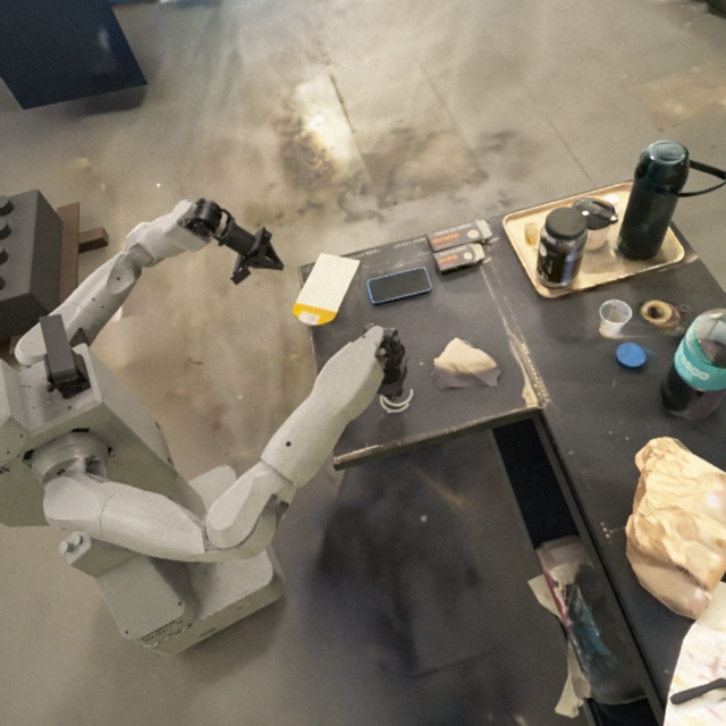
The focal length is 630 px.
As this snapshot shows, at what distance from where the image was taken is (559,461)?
1331 mm

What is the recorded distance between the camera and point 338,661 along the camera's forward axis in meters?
2.189

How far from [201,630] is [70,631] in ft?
1.997

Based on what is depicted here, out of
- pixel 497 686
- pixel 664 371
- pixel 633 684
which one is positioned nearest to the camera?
pixel 664 371

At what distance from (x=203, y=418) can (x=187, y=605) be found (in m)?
0.962

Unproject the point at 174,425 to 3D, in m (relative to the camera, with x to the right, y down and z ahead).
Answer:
(-0.846, 0.282, 2.808)

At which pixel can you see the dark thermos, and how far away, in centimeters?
(643, 212), 142.4 centimeters

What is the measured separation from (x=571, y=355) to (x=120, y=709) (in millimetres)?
1974

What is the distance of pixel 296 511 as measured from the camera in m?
2.509

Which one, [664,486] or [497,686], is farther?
[497,686]

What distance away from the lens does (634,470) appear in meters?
1.276

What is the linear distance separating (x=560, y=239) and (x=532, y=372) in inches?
11.90

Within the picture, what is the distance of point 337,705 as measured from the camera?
2118 mm

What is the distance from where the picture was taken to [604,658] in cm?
151.3

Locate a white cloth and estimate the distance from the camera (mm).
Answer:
(463,365), 1433 mm

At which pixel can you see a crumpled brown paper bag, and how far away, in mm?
(674, 500), 1124 mm

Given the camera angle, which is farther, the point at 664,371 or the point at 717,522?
the point at 664,371

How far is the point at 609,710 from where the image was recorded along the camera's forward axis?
1539 millimetres

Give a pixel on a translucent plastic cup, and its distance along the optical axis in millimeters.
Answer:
(613, 315), 1455 millimeters

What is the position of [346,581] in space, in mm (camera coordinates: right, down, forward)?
(-61, 812, 2333)

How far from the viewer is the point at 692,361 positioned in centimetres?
116.2
